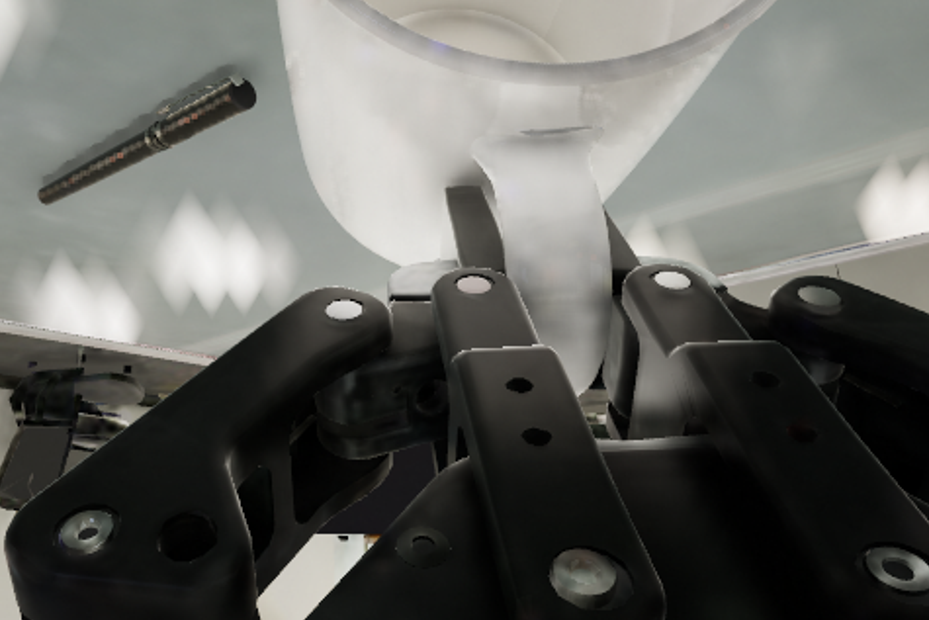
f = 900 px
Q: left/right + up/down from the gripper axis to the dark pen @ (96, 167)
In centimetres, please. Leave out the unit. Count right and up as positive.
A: [-12.6, -5.4]
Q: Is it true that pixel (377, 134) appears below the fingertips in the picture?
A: no
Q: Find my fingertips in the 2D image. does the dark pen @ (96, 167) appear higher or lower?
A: higher
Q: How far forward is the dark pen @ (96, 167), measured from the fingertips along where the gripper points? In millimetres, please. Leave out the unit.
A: 171
